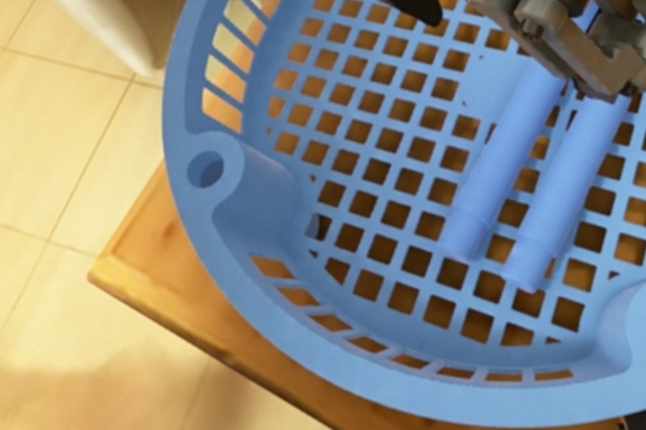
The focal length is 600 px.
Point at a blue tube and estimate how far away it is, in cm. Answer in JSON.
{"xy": [472, 214], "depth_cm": 28.7}
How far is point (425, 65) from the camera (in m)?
0.348
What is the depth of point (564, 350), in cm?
27.3
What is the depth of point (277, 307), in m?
0.248
